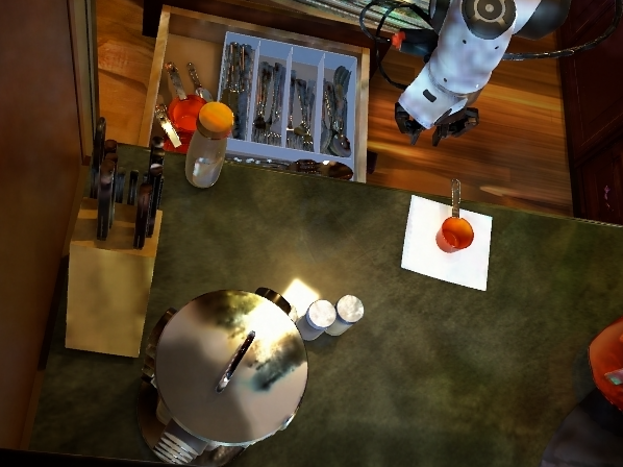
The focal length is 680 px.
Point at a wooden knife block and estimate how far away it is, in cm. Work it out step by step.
Location: (104, 272)
Edge pixels: (72, 230), (157, 243)
Size in the image = √((157 - 72)² + (243 - 230)²) = 86 px
Real size ≈ 10.5 cm
Depth = focal length · real size / size in the image = 680 · 10.5 / 86 = 83.0 cm
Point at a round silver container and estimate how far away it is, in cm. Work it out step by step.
Location: (221, 336)
Edge pixels: (154, 356), (296, 410)
Size in the image = √((296 - 154)² + (410 - 356)²) = 152 px
Real size ≈ 15.8 cm
Depth = focal length · real size / size in the image = 680 · 15.8 / 152 = 70.7 cm
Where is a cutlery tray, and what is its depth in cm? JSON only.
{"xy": [323, 68], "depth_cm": 142.7}
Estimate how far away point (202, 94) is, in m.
1.39
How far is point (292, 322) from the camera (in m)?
0.75
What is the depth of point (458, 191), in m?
1.21
